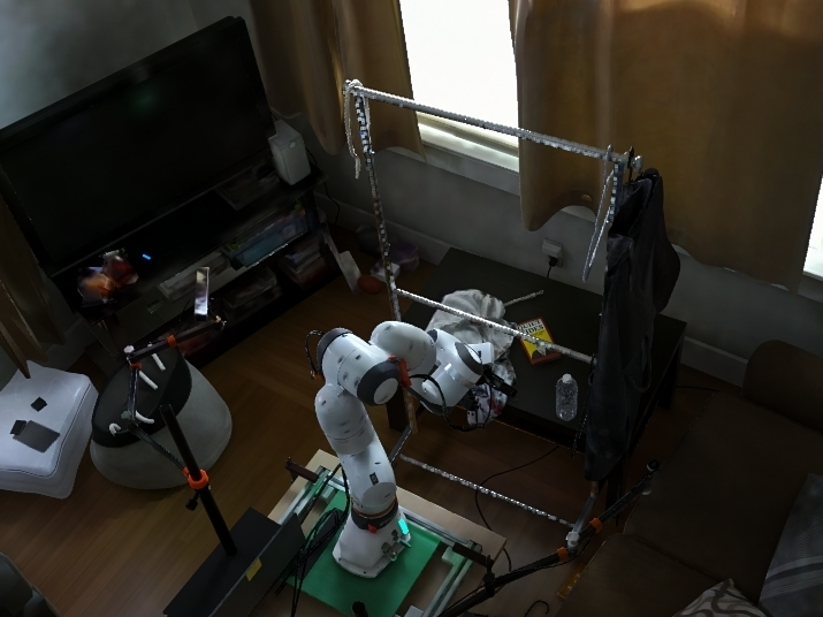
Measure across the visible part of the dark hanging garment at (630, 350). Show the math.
Actual size ≈ 77.6 cm
Edge pixels: (615, 464), (655, 168)
Apparent size = √((655 - 615)² + (464 - 168)²) = 299 px
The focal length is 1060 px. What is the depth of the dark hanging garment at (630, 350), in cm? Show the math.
Depth = focal length × actual size / apparent size = 1060 × 77.6 / 299 = 275.1 cm
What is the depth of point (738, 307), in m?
3.67
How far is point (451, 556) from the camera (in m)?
2.81
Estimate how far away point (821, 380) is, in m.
3.25
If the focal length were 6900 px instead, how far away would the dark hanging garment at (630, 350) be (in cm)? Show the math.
Depth = focal length × actual size / apparent size = 6900 × 77.6 / 299 = 1790.8 cm
